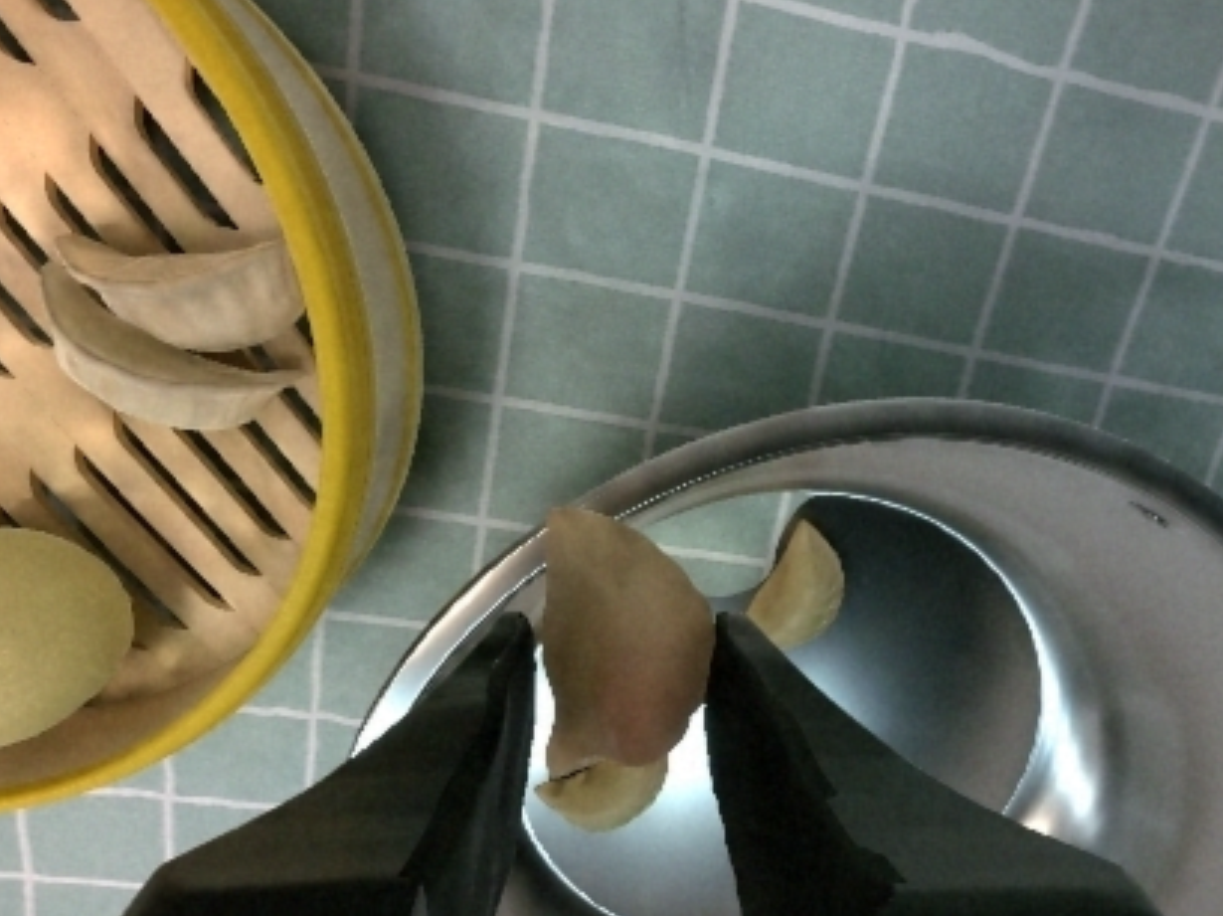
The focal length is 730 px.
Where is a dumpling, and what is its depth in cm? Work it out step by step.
Pixel: (610, 619)
Edge pixels: (627, 525), (627, 766)
Apparent size = 766 - 525 = 241 px
Actual size ≈ 3.5 cm
Distance from the camera = focal length * actual size / apparent size = 730 * 3.5 / 241 = 10.6 cm
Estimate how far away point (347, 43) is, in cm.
18.8
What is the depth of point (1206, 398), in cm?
23.7
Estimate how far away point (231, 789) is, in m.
0.254
